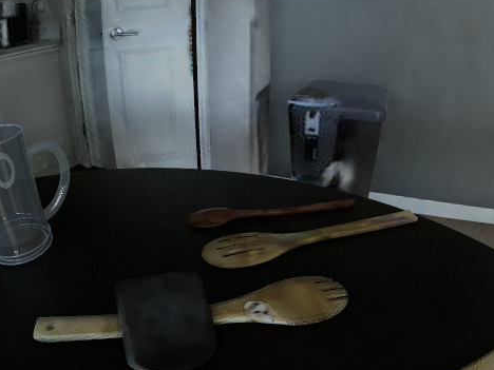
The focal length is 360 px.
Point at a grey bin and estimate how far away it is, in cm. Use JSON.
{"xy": [330, 151], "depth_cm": 141.7}
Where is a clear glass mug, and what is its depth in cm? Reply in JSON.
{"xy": [2, 219], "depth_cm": 33.3}
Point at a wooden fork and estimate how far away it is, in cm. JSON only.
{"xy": [255, 307], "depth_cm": 31.1}
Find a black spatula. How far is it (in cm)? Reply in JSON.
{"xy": [176, 318], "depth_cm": 28.6}
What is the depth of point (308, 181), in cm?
151.2
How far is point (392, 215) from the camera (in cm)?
45.2
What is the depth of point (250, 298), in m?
0.32
